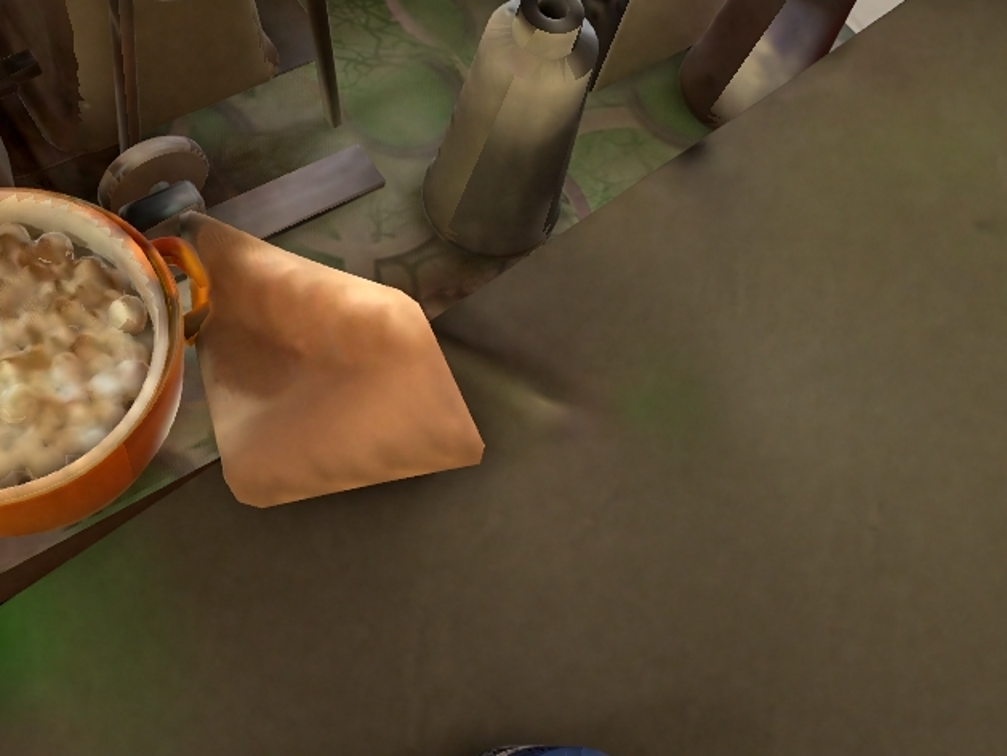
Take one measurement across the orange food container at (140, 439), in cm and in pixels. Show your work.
Real size ≈ 12.7 cm
Edges: (8, 187), (8, 536)
Size in pixels = 536 − 187 = 349 px
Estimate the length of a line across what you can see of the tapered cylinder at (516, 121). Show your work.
Real size ≈ 5.1 cm
Edges: (458, 97), (573, 145)
Size in pixels = √((573 − 458)² + (145 − 97)²) = 125 px
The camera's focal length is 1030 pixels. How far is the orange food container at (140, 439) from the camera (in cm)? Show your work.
Depth = focal length × real size ÷ size in pixels = 1030 × 12.7 ÷ 349 = 37.5 cm
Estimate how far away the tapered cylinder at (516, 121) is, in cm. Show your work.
Depth = focal length × real size ÷ size in pixels = 1030 × 5.1 ÷ 125 = 42.0 cm
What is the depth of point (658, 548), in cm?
36.2
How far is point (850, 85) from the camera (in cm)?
39.8
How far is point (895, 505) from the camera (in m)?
0.356
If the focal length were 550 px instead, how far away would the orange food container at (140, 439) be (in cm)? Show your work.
Depth = focal length × real size ÷ size in pixels = 550 × 12.7 ÷ 349 = 20.0 cm
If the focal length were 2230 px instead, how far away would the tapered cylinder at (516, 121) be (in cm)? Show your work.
Depth = focal length × real size ÷ size in pixels = 2230 × 5.1 ÷ 125 = 91.0 cm
